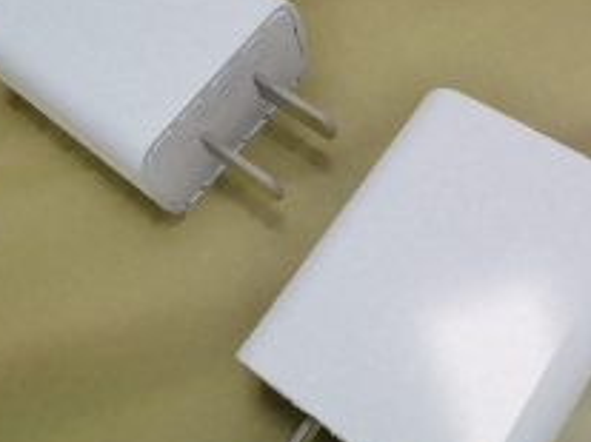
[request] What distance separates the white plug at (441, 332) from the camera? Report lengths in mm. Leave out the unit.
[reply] 88
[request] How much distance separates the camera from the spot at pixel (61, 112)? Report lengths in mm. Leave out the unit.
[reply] 112
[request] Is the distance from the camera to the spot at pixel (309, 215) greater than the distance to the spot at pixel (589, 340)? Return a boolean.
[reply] true
